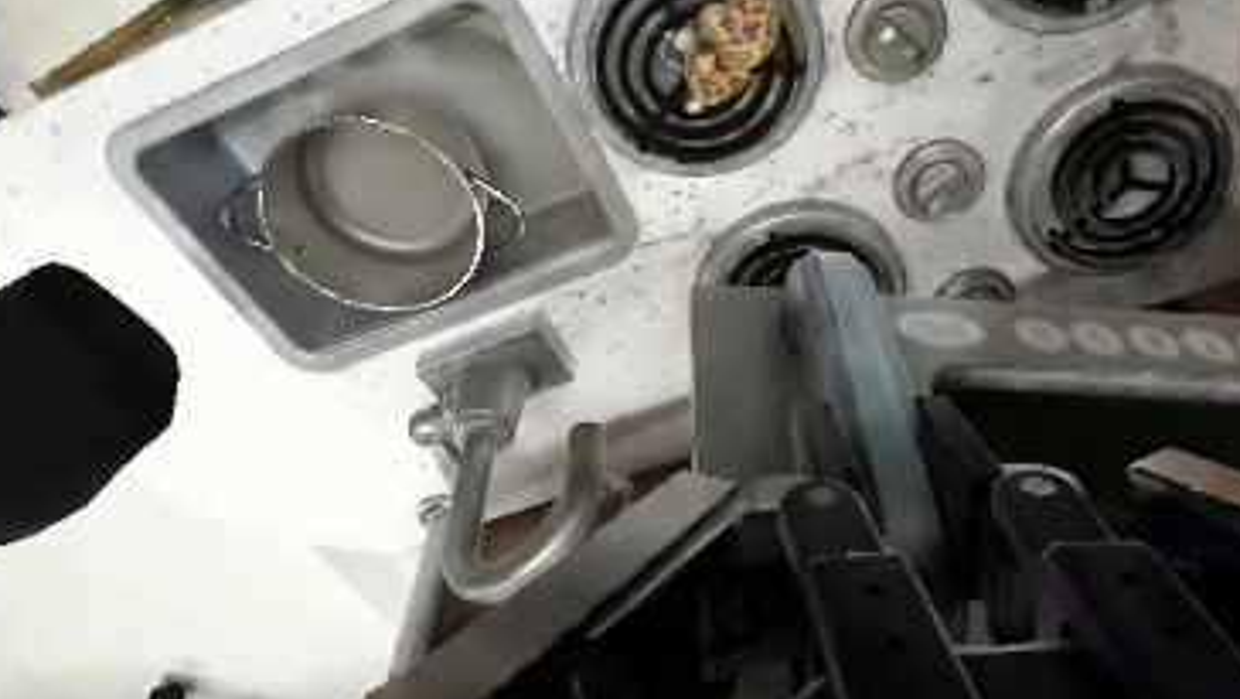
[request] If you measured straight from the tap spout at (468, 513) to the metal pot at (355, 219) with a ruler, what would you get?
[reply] About 9.1 in apart.
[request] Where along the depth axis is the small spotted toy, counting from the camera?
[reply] It's roughly 15.5 in from the lens.
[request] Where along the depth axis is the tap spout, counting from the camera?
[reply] 18.3 in or so.
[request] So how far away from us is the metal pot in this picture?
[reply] I'd estimate 22.9 in.
